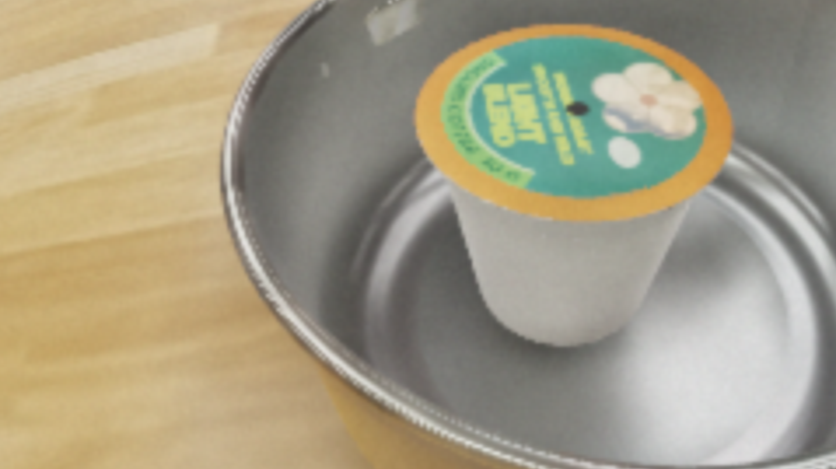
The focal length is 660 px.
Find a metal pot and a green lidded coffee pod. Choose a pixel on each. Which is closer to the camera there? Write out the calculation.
Metal pot: at (550, 467), depth ≈ 5.1 cm
Green lidded coffee pod: at (599, 183), depth ≈ 8.8 cm
Depths: 5.1 < 8.8
Closer: metal pot
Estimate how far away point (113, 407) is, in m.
0.124
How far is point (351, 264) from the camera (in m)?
0.136
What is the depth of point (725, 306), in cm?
12.1
